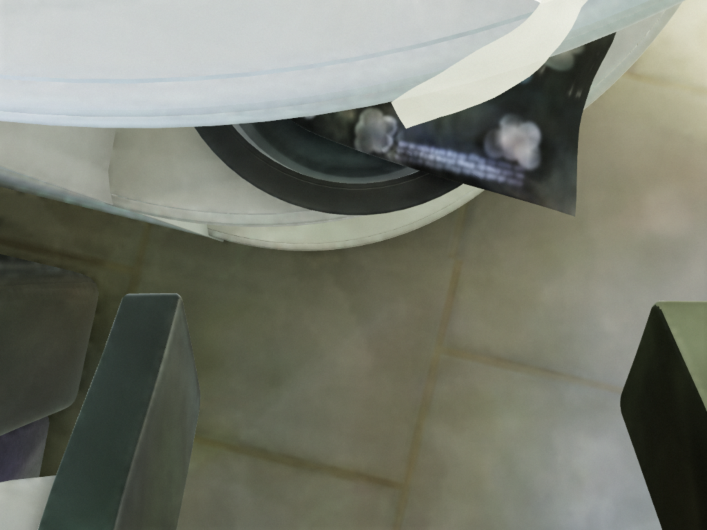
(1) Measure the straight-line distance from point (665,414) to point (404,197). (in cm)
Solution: I get 26.7 centimetres.
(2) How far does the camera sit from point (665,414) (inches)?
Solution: It's 3.6 inches away.
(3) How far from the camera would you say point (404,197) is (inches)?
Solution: It's roughly 13.9 inches from the lens.
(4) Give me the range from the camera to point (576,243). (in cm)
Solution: About 76.1 centimetres.
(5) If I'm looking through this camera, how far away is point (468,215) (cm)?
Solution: About 76.2 centimetres from the camera.
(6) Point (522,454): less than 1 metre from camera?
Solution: yes
